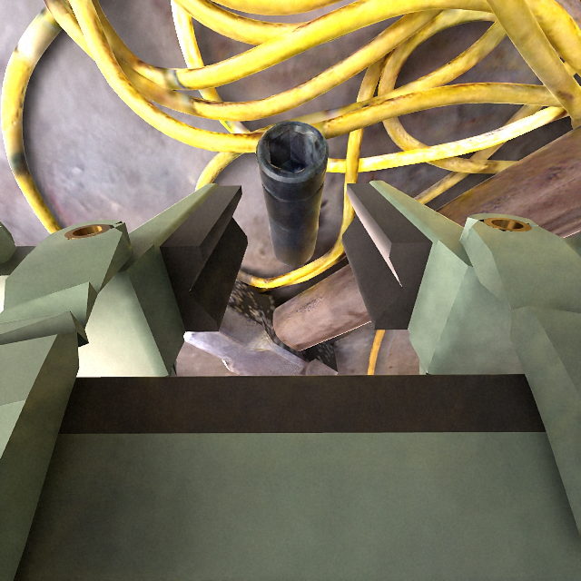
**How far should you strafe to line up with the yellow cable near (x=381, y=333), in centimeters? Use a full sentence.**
With respect to the gripper tips, the lateral displacement of the yellow cable near (x=381, y=333) is 7.0 cm right.

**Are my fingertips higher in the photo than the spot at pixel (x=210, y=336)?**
Yes.

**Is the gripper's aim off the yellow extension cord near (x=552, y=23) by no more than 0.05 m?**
No.

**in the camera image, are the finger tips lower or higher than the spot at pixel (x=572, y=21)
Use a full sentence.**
The finger tips are lower in the camera image.

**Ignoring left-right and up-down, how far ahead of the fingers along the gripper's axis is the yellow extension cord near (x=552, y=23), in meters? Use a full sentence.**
Looking down the gripper's axis, the fingertips are behind the yellow extension cord near (x=552, y=23) by 0.016 m.

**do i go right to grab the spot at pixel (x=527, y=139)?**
Yes.

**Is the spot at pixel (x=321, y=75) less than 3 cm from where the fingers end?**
No.

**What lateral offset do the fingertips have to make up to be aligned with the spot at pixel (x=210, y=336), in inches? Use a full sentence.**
The left/right displacement of the spot at pixel (x=210, y=336) relative to the tool tip is 1.8 in left.

